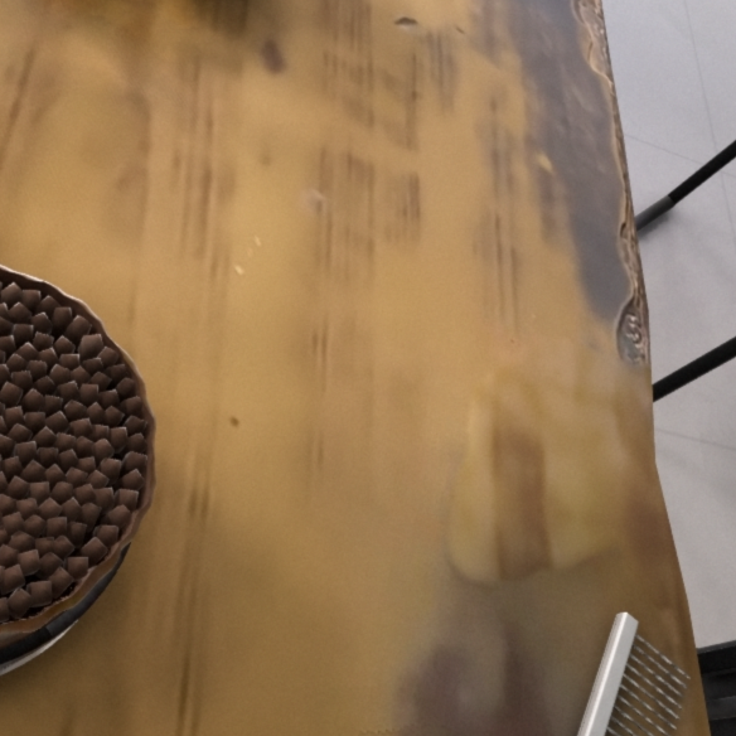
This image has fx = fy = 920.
Operator: The spot at (441,201) — depth? Tell me briefly.
Robot: Its depth is about 12.9 inches.
Operator: Judging from the image, how far is the spot at (566,327) from the spot at (98,623)? Tell me briefly.
Robot: Best guess: 7.5 inches.
Operator: Along the viewing direction, how far away is the spot at (444,156)? Tell me briefly.
Robot: Maybe 13.3 inches.
Operator: Tell me the distance from the viewpoint to the spot at (98,623). Tell me briefly.
Robot: 8.6 inches.
Operator: How far does the camera sit from the spot at (163,700)? Tell me briefly.
Robot: About 8.6 inches.
